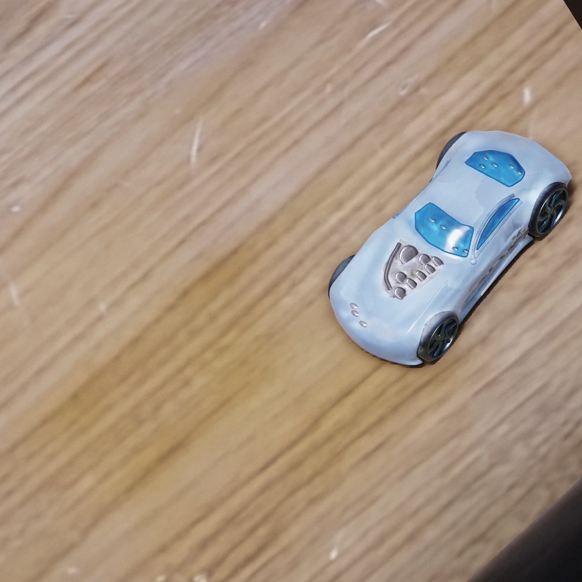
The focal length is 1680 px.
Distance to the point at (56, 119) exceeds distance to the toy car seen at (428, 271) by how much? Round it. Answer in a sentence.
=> The point at (56, 119) is farther from the camera than the toy car seen at (428, 271) by 3 inches.
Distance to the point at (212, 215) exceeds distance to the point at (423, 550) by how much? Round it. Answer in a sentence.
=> The point at (212, 215) is farther from the camera than the point at (423, 550) by 3 inches.
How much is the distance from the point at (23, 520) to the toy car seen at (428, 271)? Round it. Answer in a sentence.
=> Measured in 3D, the distance from the point at (23, 520) to the toy car seen at (428, 271) is 5 inches.
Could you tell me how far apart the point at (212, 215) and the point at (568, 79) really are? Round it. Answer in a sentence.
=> Going straight from the point at (212, 215) to the point at (568, 79) covers 4 inches.
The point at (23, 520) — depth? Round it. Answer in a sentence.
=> The distance between the lens and the point at (23, 520) is 17 inches.
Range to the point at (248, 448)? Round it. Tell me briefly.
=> The point at (248, 448) is at a depth of 17 inches.
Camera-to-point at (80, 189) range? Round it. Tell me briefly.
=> The point at (80, 189) sits 19 inches from the camera.
